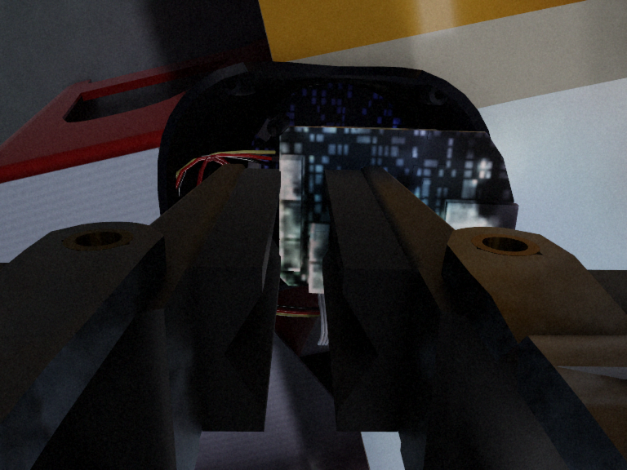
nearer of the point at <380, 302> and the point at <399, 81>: point at <380, 302>
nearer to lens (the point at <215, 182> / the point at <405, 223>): point at <405, 223>
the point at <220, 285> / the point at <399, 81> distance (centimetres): 10.6
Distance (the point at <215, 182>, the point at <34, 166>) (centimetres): 44.3
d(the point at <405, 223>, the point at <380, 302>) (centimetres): 1.6
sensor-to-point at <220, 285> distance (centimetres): 5.6
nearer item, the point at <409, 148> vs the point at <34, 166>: point at <409, 148>
